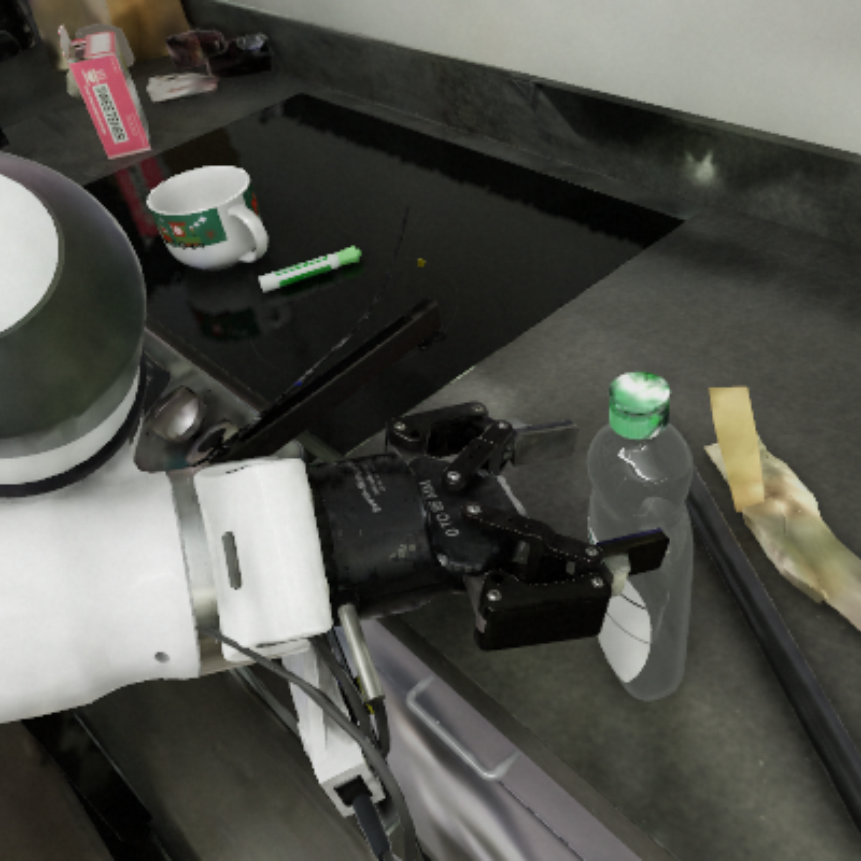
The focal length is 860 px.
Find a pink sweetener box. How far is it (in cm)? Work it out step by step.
Location: (110, 93)
Endpoints: (86, 35), (131, 154)
Apparent size = √((131 − 86)² + (154 − 35)²) = 127 px
Physical size ≈ 18.8 cm
Depth = focal length × physical size / apparent size = 860 × 18.8 / 127 = 127.3 cm
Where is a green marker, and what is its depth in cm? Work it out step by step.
Location: (317, 270)
Endpoints: (260, 285), (337, 259)
Apparent size = √((337 − 260)² + (285 − 259)²) = 81 px
Physical size ≈ 9.3 cm
Depth = focal length × physical size / apparent size = 860 × 9.3 / 81 = 98.7 cm
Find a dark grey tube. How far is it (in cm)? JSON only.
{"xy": [810, 700], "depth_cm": 52.7}
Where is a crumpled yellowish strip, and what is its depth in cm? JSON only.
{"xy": [786, 515], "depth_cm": 65.0}
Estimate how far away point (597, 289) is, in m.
0.924
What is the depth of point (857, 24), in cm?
82.7
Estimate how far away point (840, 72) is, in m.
0.864
